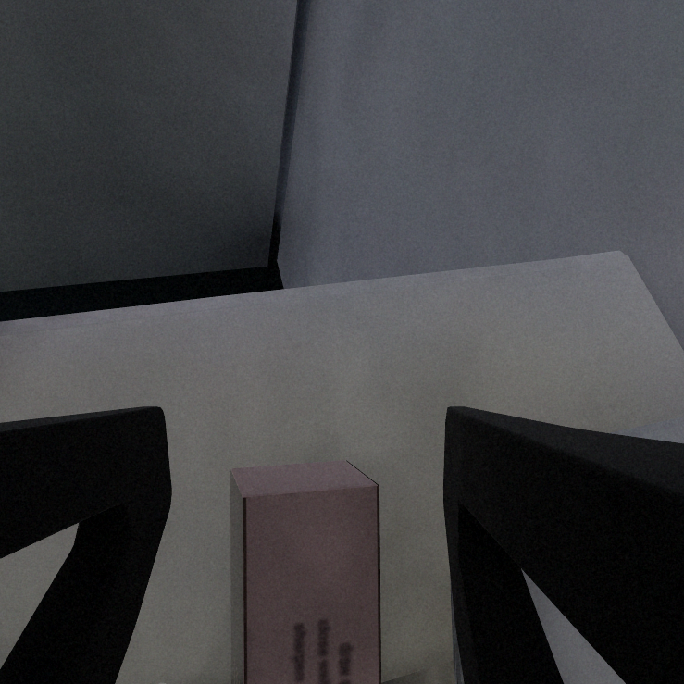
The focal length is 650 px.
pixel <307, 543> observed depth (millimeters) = 98
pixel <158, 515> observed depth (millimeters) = 86
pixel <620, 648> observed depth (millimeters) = 31
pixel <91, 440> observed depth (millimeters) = 66
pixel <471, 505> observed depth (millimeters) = 65
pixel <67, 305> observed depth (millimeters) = 1094
